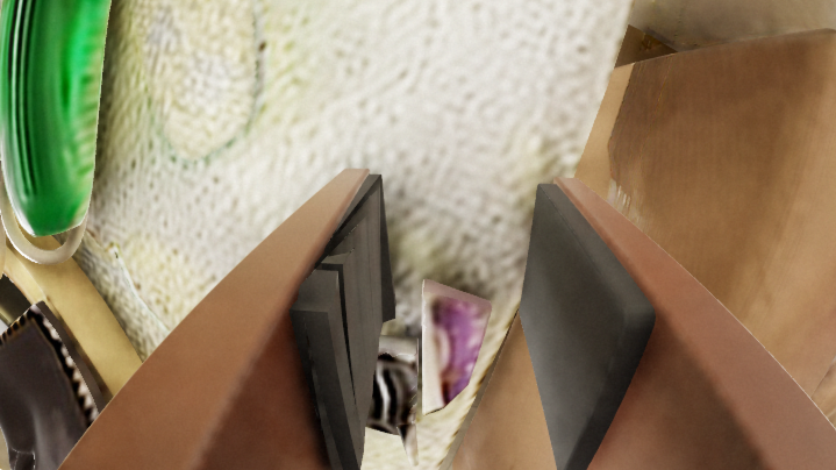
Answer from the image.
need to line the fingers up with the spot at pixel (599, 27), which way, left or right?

Easy: right.

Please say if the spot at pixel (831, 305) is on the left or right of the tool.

My answer: right.

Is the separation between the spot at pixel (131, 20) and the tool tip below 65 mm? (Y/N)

N

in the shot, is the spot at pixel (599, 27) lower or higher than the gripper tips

The spot at pixel (599, 27) is higher in the shot.

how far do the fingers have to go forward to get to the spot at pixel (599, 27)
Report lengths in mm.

10 mm along the approach axis.

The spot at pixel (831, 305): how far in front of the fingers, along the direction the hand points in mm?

Still 141 mm.

